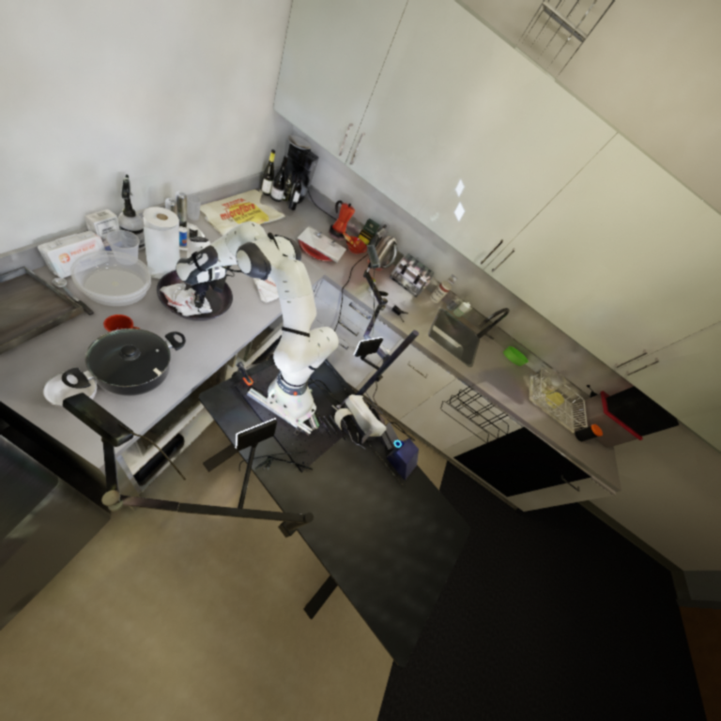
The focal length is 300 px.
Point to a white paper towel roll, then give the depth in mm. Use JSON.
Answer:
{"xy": [161, 251], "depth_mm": 1313}

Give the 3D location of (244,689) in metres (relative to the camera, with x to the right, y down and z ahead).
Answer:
(-0.569, 1.615, 1.485)

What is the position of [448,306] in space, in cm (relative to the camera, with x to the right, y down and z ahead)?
(68.5, -42.2, 236.2)

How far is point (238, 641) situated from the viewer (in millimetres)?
1564

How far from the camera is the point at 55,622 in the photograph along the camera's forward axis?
4.420ft

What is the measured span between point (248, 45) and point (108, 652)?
2.861m

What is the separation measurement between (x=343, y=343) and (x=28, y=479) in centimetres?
175.9

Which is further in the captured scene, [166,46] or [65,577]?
[65,577]

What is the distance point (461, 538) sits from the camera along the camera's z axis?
53.11 inches

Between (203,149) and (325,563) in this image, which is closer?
(325,563)

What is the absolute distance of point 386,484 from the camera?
132.9 cm

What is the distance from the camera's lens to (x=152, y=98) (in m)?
1.206

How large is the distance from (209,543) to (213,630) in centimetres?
39.7

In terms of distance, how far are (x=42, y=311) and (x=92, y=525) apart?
963mm

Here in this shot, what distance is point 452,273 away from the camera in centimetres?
225.3

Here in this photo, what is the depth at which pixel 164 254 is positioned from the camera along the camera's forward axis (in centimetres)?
133.4

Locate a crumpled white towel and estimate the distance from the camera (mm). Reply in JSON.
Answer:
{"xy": [188, 308], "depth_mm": 1376}

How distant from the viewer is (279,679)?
155.5 cm

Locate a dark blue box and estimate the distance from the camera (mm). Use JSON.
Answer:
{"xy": [407, 451], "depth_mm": 1361}

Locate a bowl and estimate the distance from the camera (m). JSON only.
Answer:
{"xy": [131, 276], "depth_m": 1.355}

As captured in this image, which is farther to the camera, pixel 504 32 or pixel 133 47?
pixel 504 32

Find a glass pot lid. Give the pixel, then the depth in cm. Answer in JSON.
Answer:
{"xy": [115, 361], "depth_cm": 104.8}
